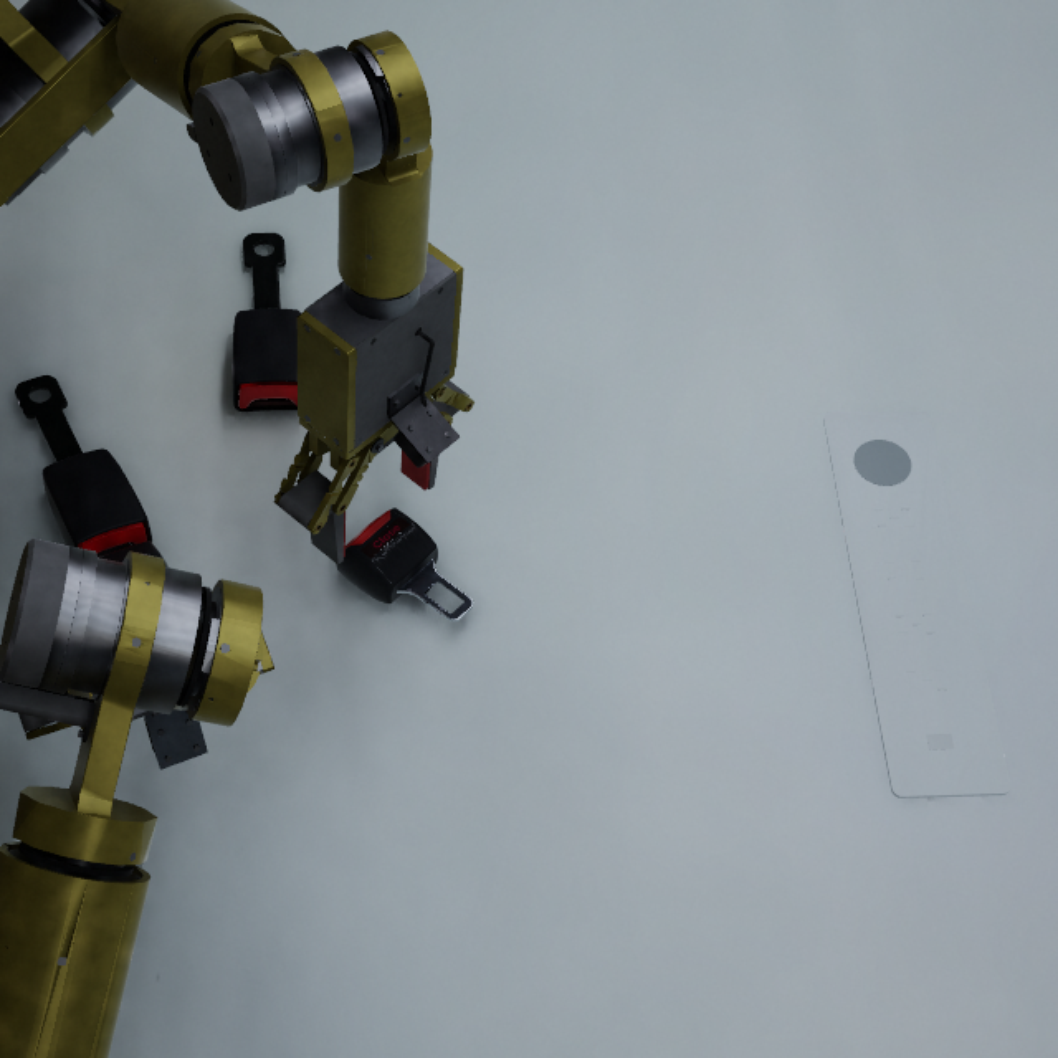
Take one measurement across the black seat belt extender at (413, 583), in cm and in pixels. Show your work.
True size: about 8.2 cm
Edges: (361, 530), (451, 621)
Size in the image = sqrt((451 - 361)^2 + (621 - 530)^2) = 128 px
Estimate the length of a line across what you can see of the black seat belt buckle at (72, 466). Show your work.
True size: about 4.5 cm
Edges: (43, 479), (109, 452)
Size in the image = sqrt((109 - 43)^2 + (479 - 452)^2) = 71 px
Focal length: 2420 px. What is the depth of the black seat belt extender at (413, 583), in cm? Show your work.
Depth = focal length * true size / size in the image = 2420 * 8.2 / 128 = 155.0 cm
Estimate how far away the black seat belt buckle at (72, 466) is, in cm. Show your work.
Depth = focal length * true size / size in the image = 2420 * 4.5 / 71 = 153.4 cm
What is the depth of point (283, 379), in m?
1.58
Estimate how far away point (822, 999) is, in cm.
138.0
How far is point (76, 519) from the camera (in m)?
1.50
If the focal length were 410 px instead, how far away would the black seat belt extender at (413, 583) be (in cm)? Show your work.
Depth = focal length * true size / size in the image = 410 * 8.2 / 128 = 26.3 cm
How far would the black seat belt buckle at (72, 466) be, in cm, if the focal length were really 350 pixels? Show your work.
Depth = focal length * true size / size in the image = 350 * 4.5 / 71 = 22.2 cm
